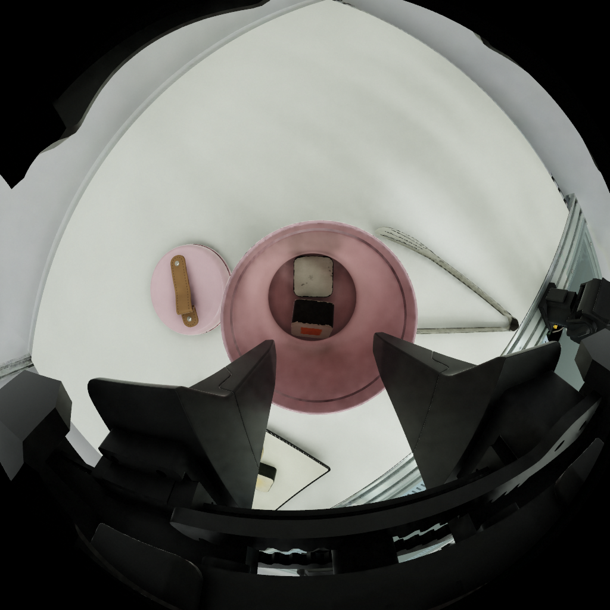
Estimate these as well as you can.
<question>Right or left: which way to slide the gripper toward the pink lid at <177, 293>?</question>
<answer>left</answer>
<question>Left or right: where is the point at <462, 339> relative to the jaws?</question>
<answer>right</answer>
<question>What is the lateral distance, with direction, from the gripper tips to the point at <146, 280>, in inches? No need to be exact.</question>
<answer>9 in left</answer>
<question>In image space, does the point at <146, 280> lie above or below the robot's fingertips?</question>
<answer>above</answer>
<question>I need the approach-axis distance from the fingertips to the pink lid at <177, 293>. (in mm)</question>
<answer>~136 mm</answer>
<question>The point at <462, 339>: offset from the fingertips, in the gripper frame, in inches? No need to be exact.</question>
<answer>8 in right, 3 in down and 6 in forward</answer>
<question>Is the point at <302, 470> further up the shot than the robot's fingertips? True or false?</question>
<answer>false</answer>
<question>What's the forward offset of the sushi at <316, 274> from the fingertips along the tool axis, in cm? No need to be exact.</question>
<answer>~13 cm</answer>
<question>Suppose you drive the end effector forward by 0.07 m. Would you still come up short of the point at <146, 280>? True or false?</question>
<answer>true</answer>
